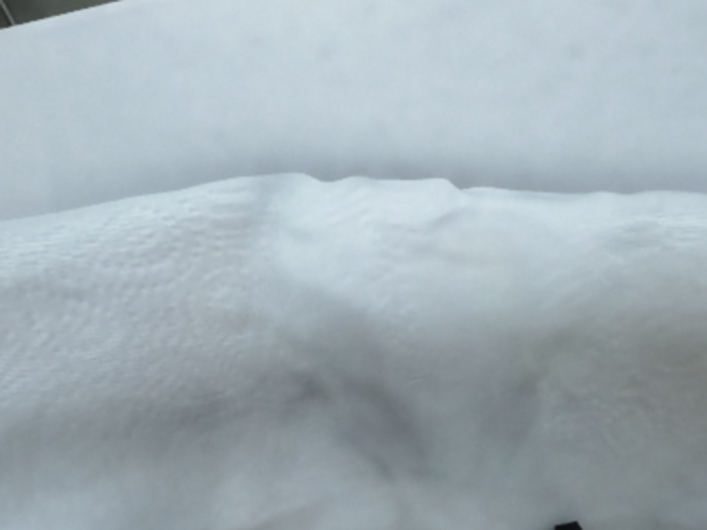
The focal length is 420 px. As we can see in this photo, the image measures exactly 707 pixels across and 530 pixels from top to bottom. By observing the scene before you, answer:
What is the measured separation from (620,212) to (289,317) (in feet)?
0.251

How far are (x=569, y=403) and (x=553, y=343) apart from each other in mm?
19

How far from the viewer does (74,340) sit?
0.099 metres

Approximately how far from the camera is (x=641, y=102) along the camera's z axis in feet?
0.292

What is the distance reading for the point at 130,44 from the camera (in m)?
0.098

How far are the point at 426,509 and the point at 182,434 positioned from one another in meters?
0.064

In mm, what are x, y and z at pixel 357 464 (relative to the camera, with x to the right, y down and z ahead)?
(3, 50, 123)

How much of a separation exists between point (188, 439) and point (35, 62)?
9.9 centimetres

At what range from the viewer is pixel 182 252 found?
0.304 feet

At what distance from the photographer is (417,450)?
0.114 meters

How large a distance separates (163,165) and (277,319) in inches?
1.91

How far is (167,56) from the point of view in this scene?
9.8 cm

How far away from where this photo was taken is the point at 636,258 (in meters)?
0.085

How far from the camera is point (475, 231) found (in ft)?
0.296

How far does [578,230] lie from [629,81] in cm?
4.1

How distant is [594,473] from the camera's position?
0.385ft

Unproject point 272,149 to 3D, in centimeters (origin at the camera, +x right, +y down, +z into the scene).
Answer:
(-2.0, -3.1, 10.4)

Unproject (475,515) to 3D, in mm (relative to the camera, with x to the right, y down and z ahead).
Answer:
(32, 60, 117)
